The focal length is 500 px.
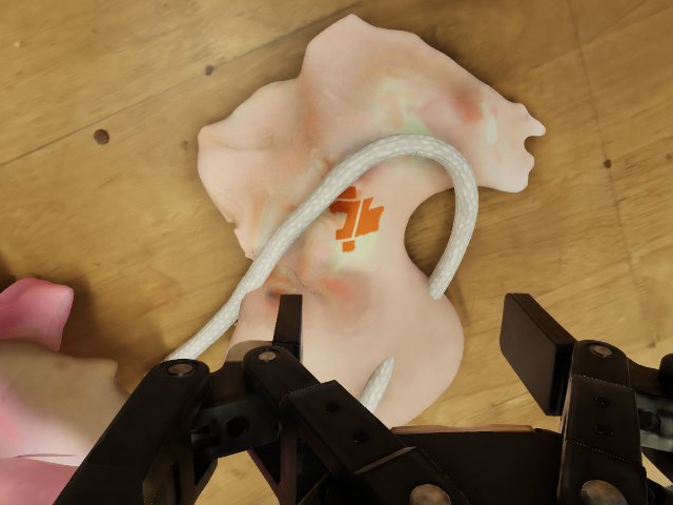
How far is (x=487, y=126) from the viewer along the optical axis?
0.300 m

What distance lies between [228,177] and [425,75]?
12.9cm

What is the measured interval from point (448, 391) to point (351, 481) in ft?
1.063

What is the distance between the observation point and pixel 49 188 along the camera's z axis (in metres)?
0.317

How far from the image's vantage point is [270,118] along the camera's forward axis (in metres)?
0.292

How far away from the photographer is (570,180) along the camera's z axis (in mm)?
334

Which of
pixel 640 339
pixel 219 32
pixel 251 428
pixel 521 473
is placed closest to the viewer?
pixel 521 473

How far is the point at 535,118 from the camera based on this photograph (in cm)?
31.9

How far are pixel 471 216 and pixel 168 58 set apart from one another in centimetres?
20.1

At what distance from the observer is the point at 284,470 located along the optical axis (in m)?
0.104

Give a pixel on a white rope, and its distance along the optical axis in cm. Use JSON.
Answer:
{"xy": [340, 174], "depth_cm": 27.6}

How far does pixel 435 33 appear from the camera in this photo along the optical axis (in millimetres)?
299

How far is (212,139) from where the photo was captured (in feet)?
0.979

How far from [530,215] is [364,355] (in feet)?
0.483

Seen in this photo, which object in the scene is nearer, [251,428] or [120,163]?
[251,428]

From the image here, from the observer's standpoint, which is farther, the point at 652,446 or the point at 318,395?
the point at 652,446

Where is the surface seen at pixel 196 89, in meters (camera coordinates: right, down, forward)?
(-0.084, -0.097, 0.303)

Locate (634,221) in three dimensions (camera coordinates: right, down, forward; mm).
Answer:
(207, -22, 346)
